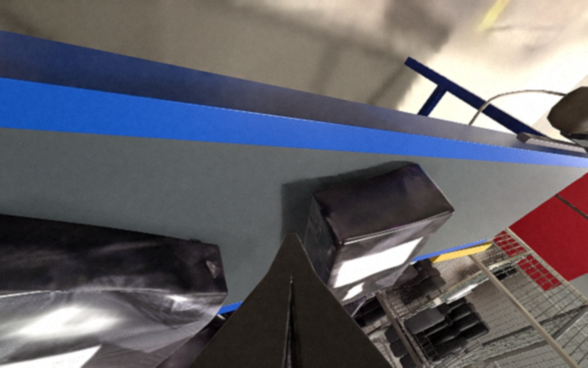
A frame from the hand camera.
the black parcel seen at (x=356, y=255) to the surface at (x=368, y=288) straight line ... 225 millimetres.
less depth (the black parcel seen at (x=356, y=255) vs the surface at (x=37, y=233)) ... The surface at (x=37, y=233).
the surface at (x=378, y=128) z distance from camera ... 358 millimetres.
proximity winner the surface at (x=383, y=200) vs the surface at (x=110, y=150) ... The surface at (x=110, y=150).
viewer distance to the surface at (x=368, y=288) ... 537 millimetres.
distance from the surface at (x=378, y=128) to the surface at (x=207, y=194) ... 261 millimetres.
the surface at (x=207, y=194) depth from viewpoint ... 323 millimetres.
depth to the surface at (x=16, y=339) ... 221 millimetres.
